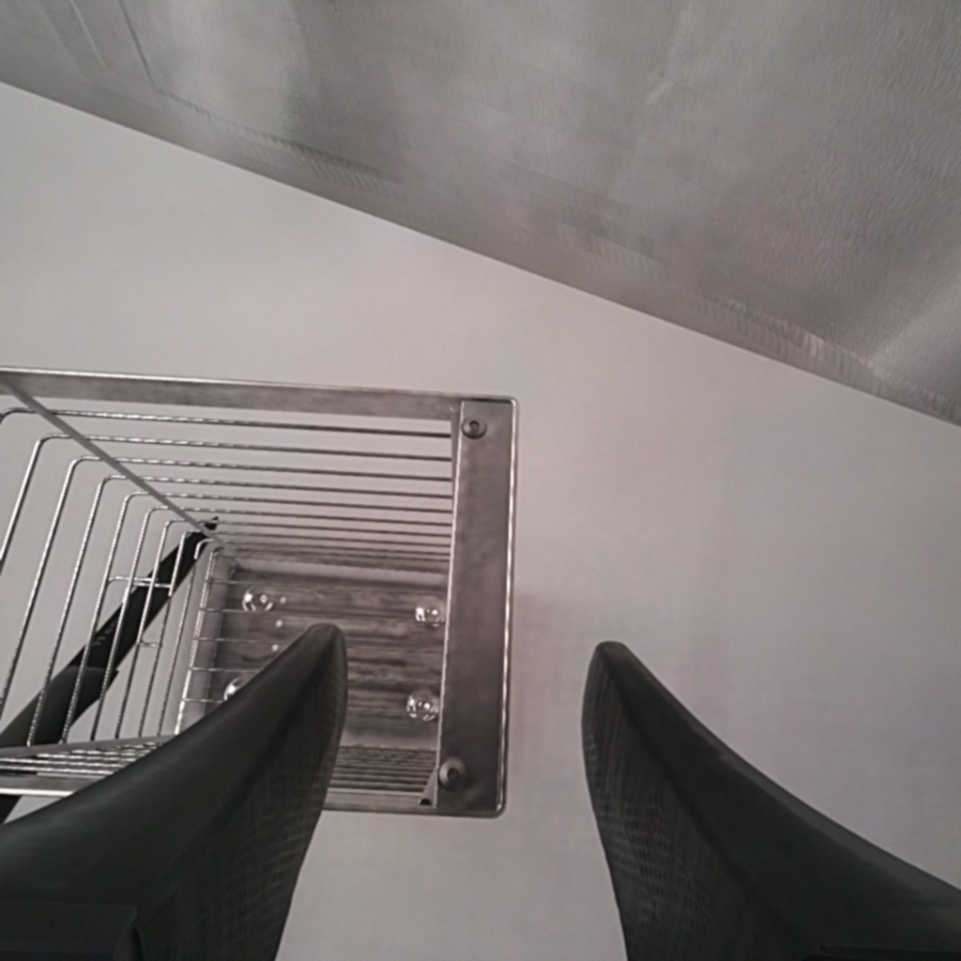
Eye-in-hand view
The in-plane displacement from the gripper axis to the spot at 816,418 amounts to 0.237 m right and 0.020 m down.
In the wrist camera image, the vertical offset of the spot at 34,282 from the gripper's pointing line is 0.070 m up.
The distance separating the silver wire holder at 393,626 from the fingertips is 0.241 m.
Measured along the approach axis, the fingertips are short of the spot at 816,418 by 0.323 m.
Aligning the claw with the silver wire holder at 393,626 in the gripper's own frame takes 0.046 m left and 0.115 m down.
